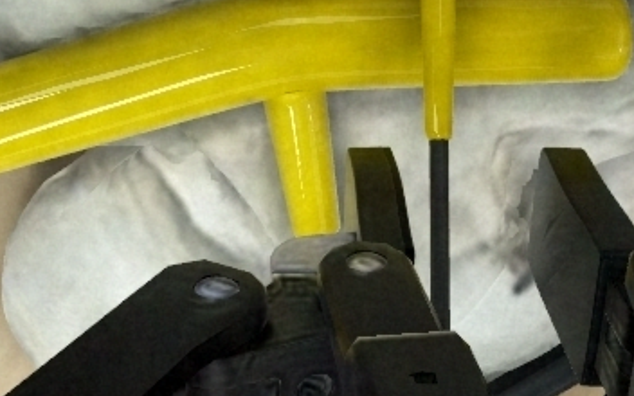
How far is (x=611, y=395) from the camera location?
136 millimetres

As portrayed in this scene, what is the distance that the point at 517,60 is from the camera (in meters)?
0.192

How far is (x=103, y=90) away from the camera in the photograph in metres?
0.189

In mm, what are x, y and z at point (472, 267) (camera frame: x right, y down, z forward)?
(34, 15, 224)

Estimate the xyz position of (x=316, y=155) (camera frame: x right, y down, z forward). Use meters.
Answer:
(0.000, -0.008, 0.204)

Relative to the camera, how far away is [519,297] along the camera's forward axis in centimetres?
23.0

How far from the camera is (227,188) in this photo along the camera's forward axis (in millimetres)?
213

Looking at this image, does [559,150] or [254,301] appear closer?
[254,301]

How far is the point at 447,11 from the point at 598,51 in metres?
0.031

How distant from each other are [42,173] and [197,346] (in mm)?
137

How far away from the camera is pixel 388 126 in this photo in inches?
8.25

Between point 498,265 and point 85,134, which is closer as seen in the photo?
point 85,134

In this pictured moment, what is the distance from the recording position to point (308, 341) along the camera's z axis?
0.398 ft

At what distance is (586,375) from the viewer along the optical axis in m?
0.144

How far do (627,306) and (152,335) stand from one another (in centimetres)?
6.0

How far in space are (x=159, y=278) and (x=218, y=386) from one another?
14mm

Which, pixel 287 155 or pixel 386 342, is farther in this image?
pixel 287 155
